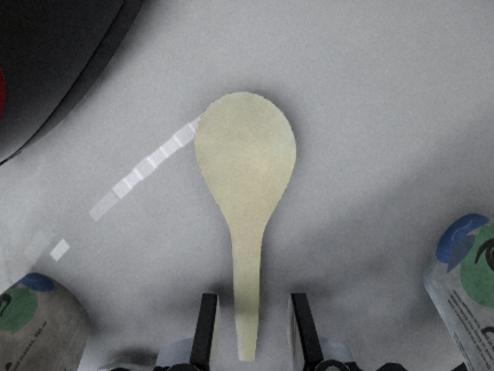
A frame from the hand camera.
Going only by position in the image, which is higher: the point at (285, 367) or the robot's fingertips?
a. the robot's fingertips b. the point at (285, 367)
a
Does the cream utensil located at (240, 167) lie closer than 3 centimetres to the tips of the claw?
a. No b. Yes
a
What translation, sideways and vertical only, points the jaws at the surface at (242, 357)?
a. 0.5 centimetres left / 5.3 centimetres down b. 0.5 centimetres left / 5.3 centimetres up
a
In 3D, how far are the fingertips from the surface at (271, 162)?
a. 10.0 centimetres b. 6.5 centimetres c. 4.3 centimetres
b
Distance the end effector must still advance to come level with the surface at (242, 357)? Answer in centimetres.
0.7 centimetres
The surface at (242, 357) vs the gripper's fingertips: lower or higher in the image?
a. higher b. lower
b
